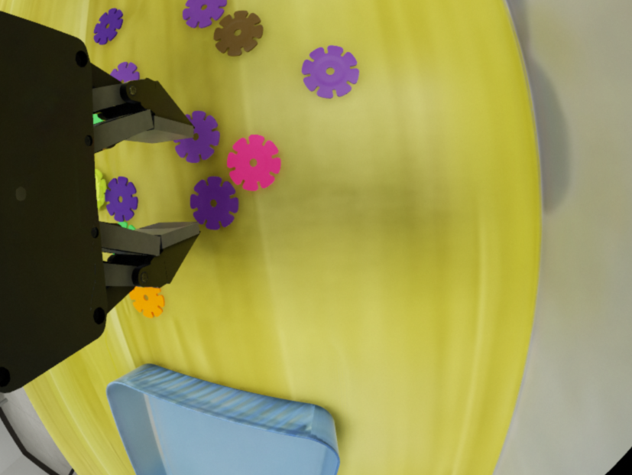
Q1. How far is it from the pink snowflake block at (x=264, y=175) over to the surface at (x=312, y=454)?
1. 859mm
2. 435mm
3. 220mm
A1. 3. 220mm

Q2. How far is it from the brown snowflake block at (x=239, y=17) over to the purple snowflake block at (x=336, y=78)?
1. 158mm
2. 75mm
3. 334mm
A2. 2. 75mm

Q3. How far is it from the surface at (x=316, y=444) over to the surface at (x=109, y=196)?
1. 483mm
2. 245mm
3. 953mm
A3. 2. 245mm

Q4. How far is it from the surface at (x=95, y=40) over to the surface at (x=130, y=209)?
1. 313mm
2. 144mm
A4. 2. 144mm

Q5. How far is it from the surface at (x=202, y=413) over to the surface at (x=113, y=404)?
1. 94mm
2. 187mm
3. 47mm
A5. 1. 94mm

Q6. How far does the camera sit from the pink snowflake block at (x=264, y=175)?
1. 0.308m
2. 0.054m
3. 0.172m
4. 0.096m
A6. 3. 0.172m

